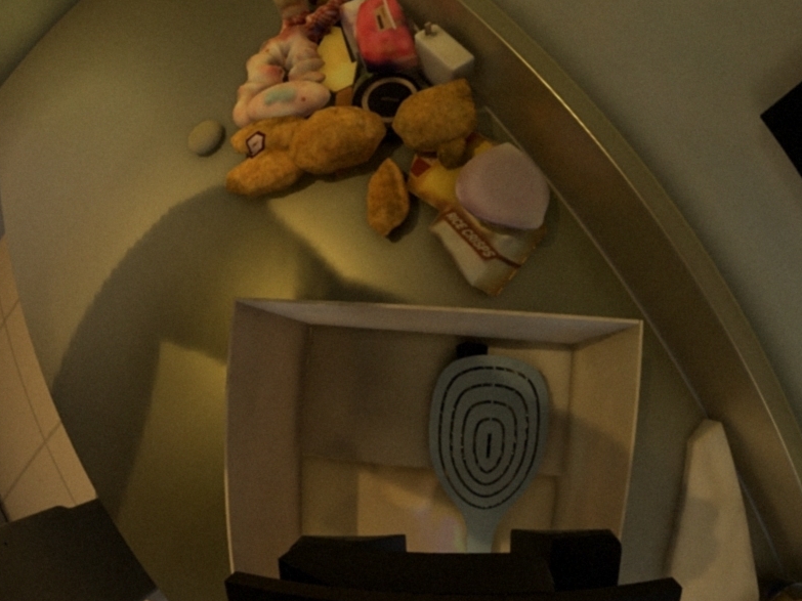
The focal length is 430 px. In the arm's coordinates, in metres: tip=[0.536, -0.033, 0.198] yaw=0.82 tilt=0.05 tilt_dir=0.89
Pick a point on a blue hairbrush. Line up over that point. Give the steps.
Blue hairbrush: pixel (482, 519)
Going straight down, the gripper lands at: (453, 476)
Gap right in the picture ≈ 0.021 m
Gap up in the picture ≈ -0.035 m
Picture right, in the arm's axes = (cos(yaw), sin(yaw)) = (cos(0.82), sin(0.82)) = (0.682, 0.731)
Picture up, in the arm's axes = (-sin(yaw), cos(yaw)) = (-0.731, 0.682)
Move = gap right × picture right + gap up × picture up = 0.021 × (0.682, 0.731) + (-0.035) × (-0.731, 0.682) = (0.040, -0.009) m
Goal = tip + move = (0.536, -0.033) + (0.040, -0.009) = (0.576, -0.042) m
Distance to move = √(0.040² + (-0.009)²) = 0.041 m
Lined up already (within 0.02 m)? 0.041 ≥ 0.02, so no
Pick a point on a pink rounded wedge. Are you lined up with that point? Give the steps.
Pink rounded wedge: pixel (489, 178)
Going straight down, the gripper lands at: (453, 476)
Gap right in the picture ≈ 0.026 m
Gap up in the picture ≈ 0.221 m
Picture right, in the arm's axes = (cos(yaw), sin(yaw)) = (cos(0.82), sin(0.82)) = (0.682, 0.731)
Picture up, in the arm's axes = (-sin(yaw), cos(yaw)) = (-0.731, 0.682)
Move = gap right × picture right + gap up × picture up = 0.026 × (0.682, 0.731) + 0.221 × (-0.731, 0.682) = (-0.144, 0.170) m
Goal = tip + move = (0.536, -0.033) + (-0.144, 0.170) = (0.392, 0.137) m
Distance to move = √((-0.144)² + 0.170²) = 0.223 m
Lined up (within 0.02 m)? 0.223 ≥ 0.02, so no
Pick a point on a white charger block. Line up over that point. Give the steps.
White charger block: pixel (439, 54)
Going straight down, the gripper lands at: (453, 476)
Gap right in the picture ≈ -0.014 m
Gap up in the picture ≈ 0.332 m
Picture right, in the arm's axes = (cos(yaw), sin(yaw)) = (cos(0.82), sin(0.82)) = (0.682, 0.731)
Picture up, in the arm's axes = (-sin(yaw), cos(yaw)) = (-0.731, 0.682)
Move = gap right × picture right + gap up × picture up = -0.014 × (0.682, 0.731) + 0.332 × (-0.731, 0.682) = (-0.252, 0.216) m
Goal = tip + move = (0.536, -0.033) + (-0.252, 0.216) = (0.284, 0.183) m
Distance to move = √((-0.252)² + 0.216²) = 0.332 m
Lined up already (within 0.02 m)? 0.332 ≥ 0.02, so no
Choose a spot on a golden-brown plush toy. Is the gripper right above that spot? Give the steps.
Golden-brown plush toy: pixel (304, 141)
Going straight down, the gripper lands at: (453, 476)
Gap right in the picture ≈ -0.126 m
Gap up in the picture ≈ 0.263 m
Picture right, in the arm's axes = (cos(yaw), sin(yaw)) = (cos(0.82), sin(0.82)) = (0.682, 0.731)
Picture up, in the arm's axes = (-sin(yaw), cos(yaw)) = (-0.731, 0.682)
Move = gap right × picture right + gap up × picture up = -0.126 × (0.682, 0.731) + 0.263 × (-0.731, 0.682) = (-0.278, 0.087) m
Goal = tip + move = (0.536, -0.033) + (-0.278, 0.087) = (0.258, 0.054) m
Distance to move = √((-0.278)² + 0.087²) = 0.291 m
Lined up (within 0.02 m)? 0.291 ≥ 0.02, so no
